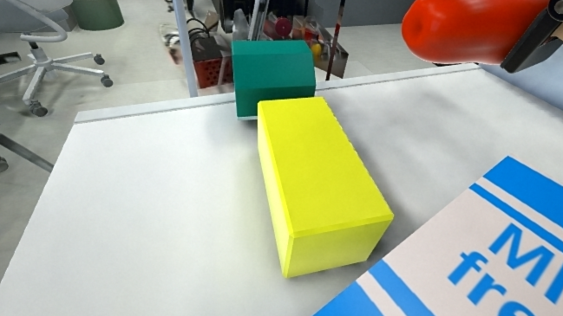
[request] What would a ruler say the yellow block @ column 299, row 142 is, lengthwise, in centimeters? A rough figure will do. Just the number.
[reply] 6
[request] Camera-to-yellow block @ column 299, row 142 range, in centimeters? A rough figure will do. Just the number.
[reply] 8
